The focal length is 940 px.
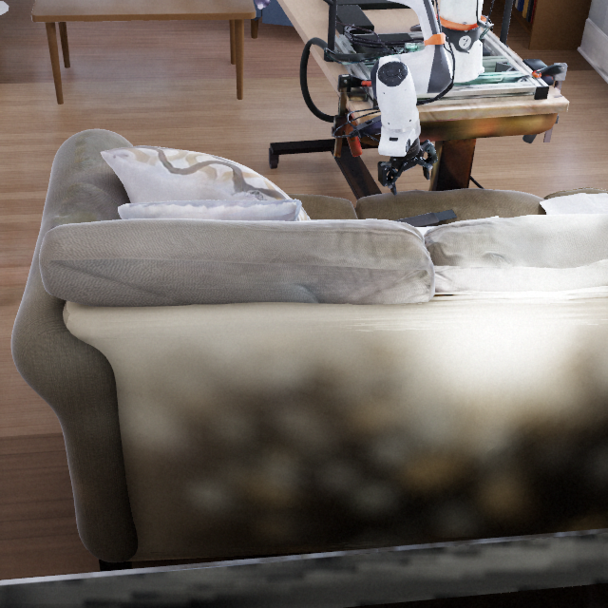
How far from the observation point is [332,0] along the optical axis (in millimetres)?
2674

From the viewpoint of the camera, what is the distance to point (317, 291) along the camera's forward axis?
67.34 inches

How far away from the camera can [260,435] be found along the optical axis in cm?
188.6

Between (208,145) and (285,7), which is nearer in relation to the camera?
(285,7)

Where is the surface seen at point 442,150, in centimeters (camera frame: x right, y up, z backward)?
(38.6, 42.8, -261.6)

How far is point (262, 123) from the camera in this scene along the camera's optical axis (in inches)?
162.15

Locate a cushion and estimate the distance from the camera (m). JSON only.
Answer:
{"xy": [514, 241], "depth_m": 1.765}

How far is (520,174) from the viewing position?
379.8 centimetres

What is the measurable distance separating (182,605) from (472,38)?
1.60 metres

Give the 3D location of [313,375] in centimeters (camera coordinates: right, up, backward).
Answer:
(1.7, -13.8, -180.6)

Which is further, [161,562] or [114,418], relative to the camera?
[161,562]

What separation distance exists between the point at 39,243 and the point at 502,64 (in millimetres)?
1466

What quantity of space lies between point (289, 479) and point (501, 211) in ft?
3.39

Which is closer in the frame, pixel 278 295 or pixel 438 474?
pixel 278 295

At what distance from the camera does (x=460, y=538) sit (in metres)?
2.13

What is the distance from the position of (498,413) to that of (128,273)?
0.80m

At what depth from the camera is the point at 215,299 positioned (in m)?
1.71

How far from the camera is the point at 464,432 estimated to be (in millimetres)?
1932
